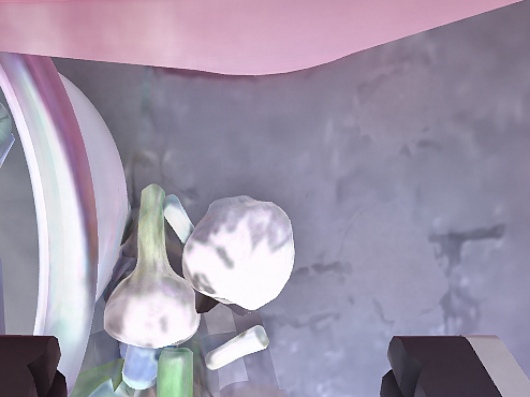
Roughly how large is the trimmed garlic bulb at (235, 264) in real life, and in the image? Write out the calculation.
Actual size ≈ 4.9 cm
Opposite edges: (226, 303), (253, 198)
Apparent size = sqrt((253 - 226)^2 + (303 - 198)^2) = 108 px
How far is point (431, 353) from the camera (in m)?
0.074
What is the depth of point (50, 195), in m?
0.131
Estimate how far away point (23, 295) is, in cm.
27.1
